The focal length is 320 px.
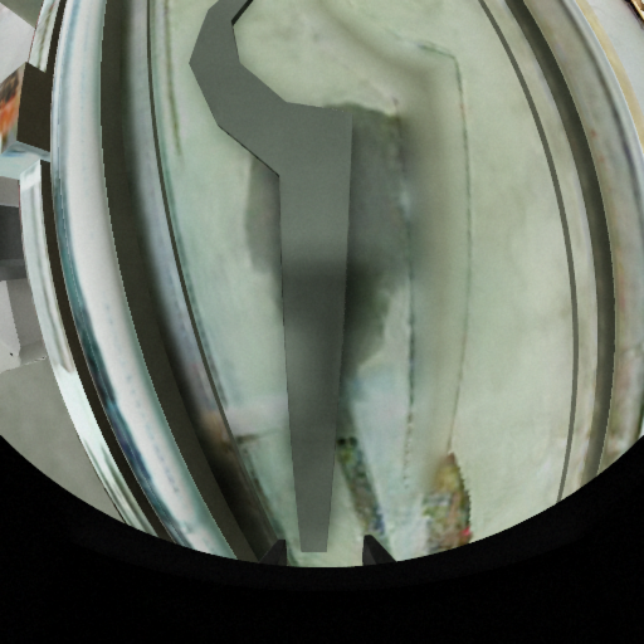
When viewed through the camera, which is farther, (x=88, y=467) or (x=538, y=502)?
(x=88, y=467)

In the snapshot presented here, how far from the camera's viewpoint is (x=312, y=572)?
14mm

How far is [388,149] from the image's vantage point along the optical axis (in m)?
0.126

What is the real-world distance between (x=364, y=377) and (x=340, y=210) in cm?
7.4

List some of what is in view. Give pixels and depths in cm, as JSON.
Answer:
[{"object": "dark hook spanner", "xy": [313, 396], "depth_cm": 13.9}, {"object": "metal guide rail", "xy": [150, 310], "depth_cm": 13.0}]

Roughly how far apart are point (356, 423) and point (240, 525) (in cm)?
9.2

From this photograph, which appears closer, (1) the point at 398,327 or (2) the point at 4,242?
(1) the point at 398,327

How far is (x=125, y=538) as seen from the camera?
1.3cm

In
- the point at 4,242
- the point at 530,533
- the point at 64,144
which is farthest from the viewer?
the point at 4,242

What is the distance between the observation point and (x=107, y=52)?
0.096 meters

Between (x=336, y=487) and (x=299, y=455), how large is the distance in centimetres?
3.1

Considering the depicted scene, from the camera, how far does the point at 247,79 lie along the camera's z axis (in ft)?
0.374

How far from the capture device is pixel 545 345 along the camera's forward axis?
0.142 m

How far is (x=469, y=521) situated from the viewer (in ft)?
0.531

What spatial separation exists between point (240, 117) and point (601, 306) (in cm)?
20.3

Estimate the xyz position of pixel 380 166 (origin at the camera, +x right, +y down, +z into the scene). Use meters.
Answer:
(0.025, -0.067, 0.127)

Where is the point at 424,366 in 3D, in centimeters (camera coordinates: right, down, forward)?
(4.7, 2.1, 14.3)

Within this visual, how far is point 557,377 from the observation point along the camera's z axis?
0.477 feet
